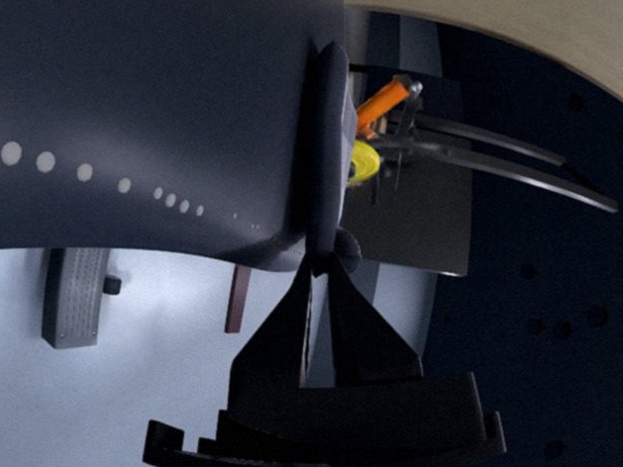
Operator: Let me check the distance from the dark grey cloth at column 334, row 104 to pixel column 15, row 294. Reply in plain English.
Robot: 52.3 cm or so.
Operator: Can you tell how far pixel column 273, row 264 is from the camera? Reply in plain English.
Robot: The camera is 15.0 cm from pixel column 273, row 264.
Operator: If I drew a straight line from pixel column 307, row 129 to pixel column 273, row 264, how long would it be? Reply in plain English.
Robot: About 7.7 cm, straight-line.
Operator: depth from camera for pixel column 83, row 437
Reply in plain English.
Robot: Roughly 34.2 cm.
Operator: Which object lies further away from the lens, pixel column 191, row 325 or pixel column 326, row 48? Reply in plain English.
Robot: Pixel column 191, row 325 lies farther out.
Operator: I'd like to know which is nearer the camera: pixel column 242, row 217 or the dark grey cloth at column 334, row 104. Reply in plain English.
Robot: I'd say pixel column 242, row 217.
Operator: Compare the depth of pixel column 307, row 129 and pixel column 15, row 294. Which is farther? Reply in plain English.
Robot: It's pixel column 15, row 294.
